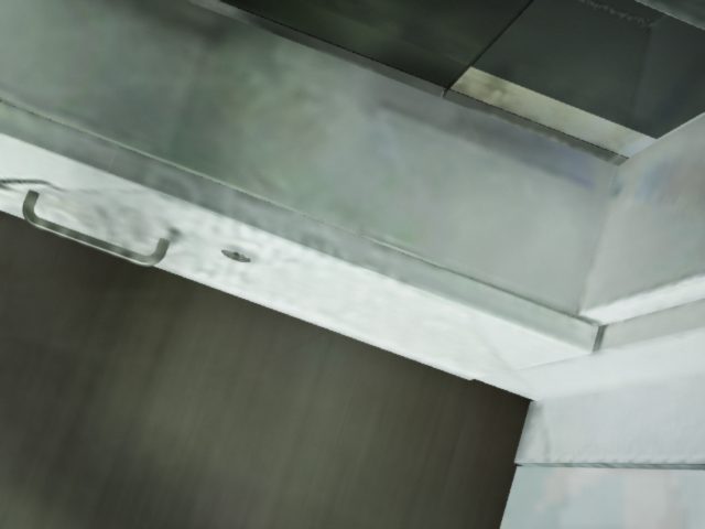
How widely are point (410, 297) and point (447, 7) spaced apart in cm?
21.1

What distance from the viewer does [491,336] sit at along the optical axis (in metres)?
0.78

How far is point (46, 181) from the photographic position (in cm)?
75.8

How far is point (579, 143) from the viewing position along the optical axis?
2.452 ft

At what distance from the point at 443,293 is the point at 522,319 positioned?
5.7cm

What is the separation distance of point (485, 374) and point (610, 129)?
0.29m

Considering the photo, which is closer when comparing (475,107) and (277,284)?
(475,107)

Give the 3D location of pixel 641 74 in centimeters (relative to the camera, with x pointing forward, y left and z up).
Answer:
(62.6, -16.6, 10.9)

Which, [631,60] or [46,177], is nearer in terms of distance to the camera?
[631,60]

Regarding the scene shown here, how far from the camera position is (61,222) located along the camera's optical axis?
2.888 ft

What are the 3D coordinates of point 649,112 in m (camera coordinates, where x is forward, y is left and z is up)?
(0.671, -0.182, 0.093)

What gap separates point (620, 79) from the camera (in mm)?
640

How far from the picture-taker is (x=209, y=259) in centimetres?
83.6

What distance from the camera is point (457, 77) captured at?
71.2 centimetres

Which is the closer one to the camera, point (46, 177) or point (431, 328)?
point (46, 177)

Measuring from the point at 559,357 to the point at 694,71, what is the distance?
9.81 inches

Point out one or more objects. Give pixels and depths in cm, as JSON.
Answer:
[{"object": "drawer", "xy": [334, 284], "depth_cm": 78.4}]

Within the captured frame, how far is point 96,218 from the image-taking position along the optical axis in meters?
0.82
